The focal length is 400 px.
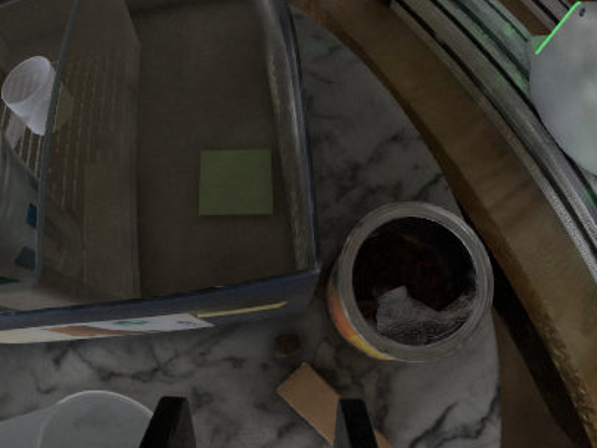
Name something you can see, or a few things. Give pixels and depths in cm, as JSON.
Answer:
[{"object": "green sticky note", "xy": [226, 182], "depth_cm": 27.1}, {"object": "open can", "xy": [425, 304], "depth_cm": 23.5}]

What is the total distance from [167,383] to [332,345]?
10.8 centimetres

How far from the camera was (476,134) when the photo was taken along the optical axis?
0.335 metres

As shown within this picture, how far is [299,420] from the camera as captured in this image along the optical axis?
22.6cm

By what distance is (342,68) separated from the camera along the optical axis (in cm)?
31.6

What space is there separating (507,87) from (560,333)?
219 millimetres

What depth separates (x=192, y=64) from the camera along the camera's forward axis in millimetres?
309

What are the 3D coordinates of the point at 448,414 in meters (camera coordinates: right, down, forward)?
(0.100, 0.124, 0.229)

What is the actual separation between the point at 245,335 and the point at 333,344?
0.184 feet

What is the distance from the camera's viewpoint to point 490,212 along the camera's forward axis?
0.310 metres

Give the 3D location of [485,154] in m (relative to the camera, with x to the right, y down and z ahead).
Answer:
(0.168, -0.064, 0.329)

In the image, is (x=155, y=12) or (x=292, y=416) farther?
(x=155, y=12)

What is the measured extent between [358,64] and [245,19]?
11.1 centimetres

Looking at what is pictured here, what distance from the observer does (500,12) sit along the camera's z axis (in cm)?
35.2

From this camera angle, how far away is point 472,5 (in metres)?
0.357

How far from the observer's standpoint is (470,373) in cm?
23.9

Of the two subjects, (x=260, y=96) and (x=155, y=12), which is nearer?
(x=260, y=96)

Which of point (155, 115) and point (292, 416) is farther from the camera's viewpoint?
point (155, 115)
